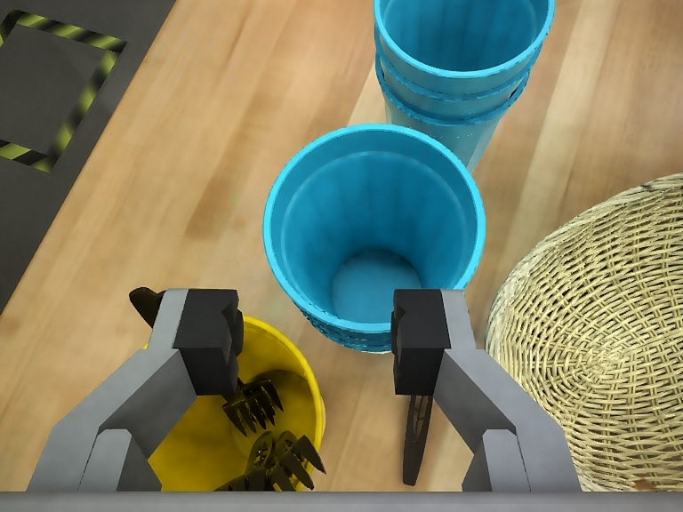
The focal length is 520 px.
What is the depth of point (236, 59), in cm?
40.7
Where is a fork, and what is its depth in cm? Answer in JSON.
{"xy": [411, 466], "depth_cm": 31.0}
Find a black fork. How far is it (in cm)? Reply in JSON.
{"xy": [287, 464], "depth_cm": 18.4}
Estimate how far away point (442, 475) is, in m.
0.310
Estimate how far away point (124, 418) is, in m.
0.092
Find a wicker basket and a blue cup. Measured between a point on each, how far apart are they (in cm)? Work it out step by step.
Wicker basket: pixel (516, 365), depth: about 30.1 cm
Blue cup: pixel (422, 217), depth: about 23.4 cm
Offset in the image plane: about 10.3 cm
Depth offset = 30.1 - 23.4 = 6.7 cm
Straight-line distance = sqrt(offset in the image plane^2 + depth offset^2) = sqrt(10.3^2 + 6.7^2) = 12.3 cm
